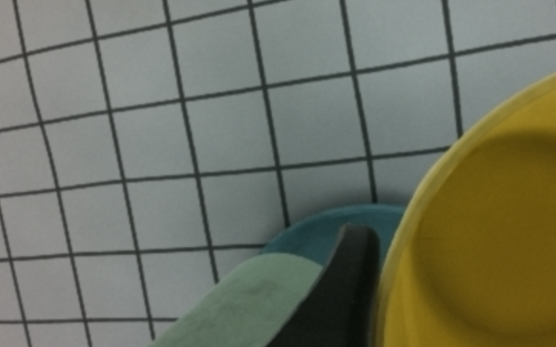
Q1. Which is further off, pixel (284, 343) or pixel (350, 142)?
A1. pixel (350, 142)

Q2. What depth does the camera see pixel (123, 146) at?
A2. 37.7 cm

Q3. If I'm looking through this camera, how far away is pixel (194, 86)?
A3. 35.1 cm

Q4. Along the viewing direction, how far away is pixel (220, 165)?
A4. 35.3 cm

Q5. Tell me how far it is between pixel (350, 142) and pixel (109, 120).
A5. 13.8 cm

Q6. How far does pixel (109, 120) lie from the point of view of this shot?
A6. 37.8 cm

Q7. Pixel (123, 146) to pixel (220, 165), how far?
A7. 6.0 cm

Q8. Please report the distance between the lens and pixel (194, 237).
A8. 36.8 cm

